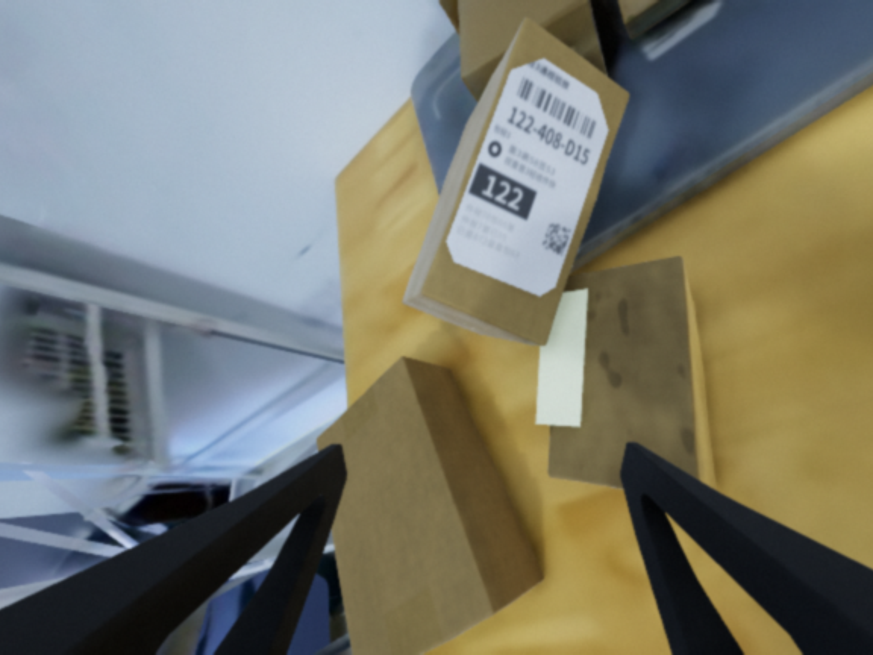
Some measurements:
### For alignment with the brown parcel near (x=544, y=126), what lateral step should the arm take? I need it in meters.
right by 0.032 meters

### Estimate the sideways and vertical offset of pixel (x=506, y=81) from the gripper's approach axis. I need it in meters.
right by 0.010 meters, then up by 0.132 meters

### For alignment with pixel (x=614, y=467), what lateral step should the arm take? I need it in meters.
right by 0.062 meters

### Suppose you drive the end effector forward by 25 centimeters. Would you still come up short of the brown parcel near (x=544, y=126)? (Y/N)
N

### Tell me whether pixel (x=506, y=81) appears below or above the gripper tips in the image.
above

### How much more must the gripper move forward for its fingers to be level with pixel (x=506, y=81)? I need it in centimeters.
around 13.5 centimeters

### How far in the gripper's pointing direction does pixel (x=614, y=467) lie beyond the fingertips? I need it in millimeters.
around 42 millimeters

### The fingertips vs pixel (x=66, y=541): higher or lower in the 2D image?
higher

